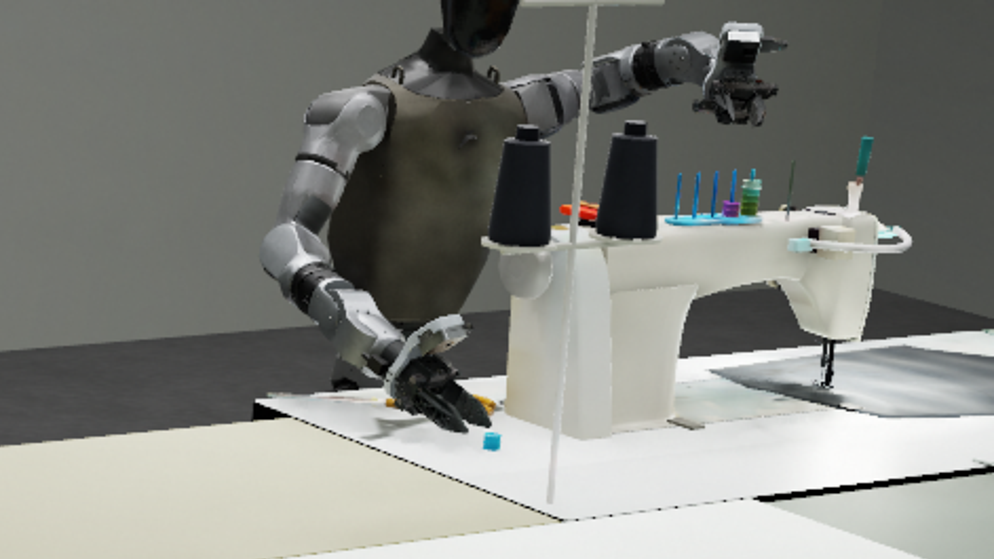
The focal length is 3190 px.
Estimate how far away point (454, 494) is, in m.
3.330
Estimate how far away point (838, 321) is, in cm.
384.8
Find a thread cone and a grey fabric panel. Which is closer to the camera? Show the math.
Thread cone: pixel (511, 203), depth ≈ 316.0 cm
Grey fabric panel: pixel (902, 368), depth ≈ 405.7 cm
Depths: 316.0 < 405.7
Answer: thread cone
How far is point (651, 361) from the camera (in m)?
3.678
